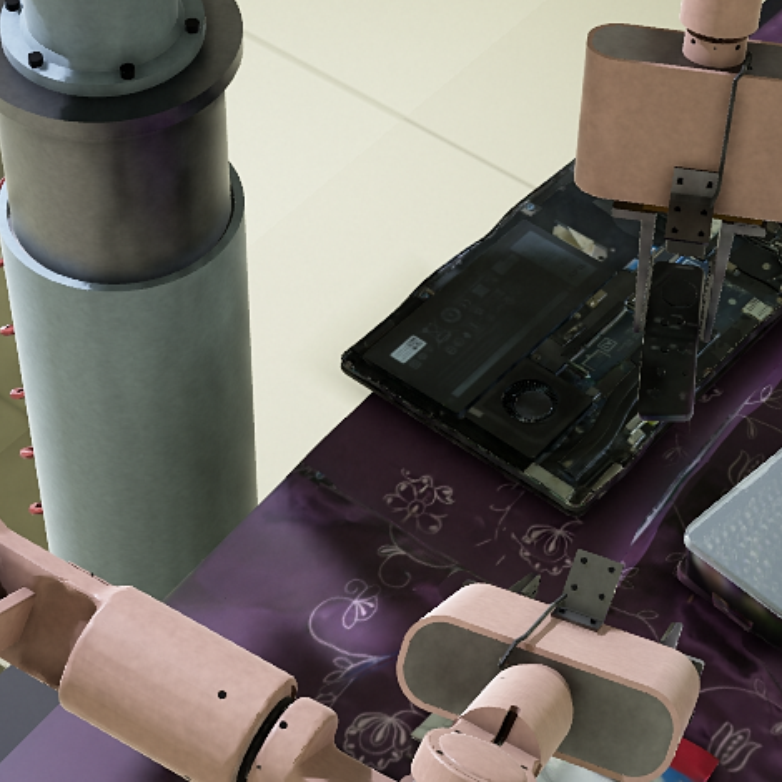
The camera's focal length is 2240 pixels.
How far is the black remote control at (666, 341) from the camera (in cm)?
142.5
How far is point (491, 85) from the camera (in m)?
2.949
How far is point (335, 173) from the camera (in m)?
2.827
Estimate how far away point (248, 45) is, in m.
2.991
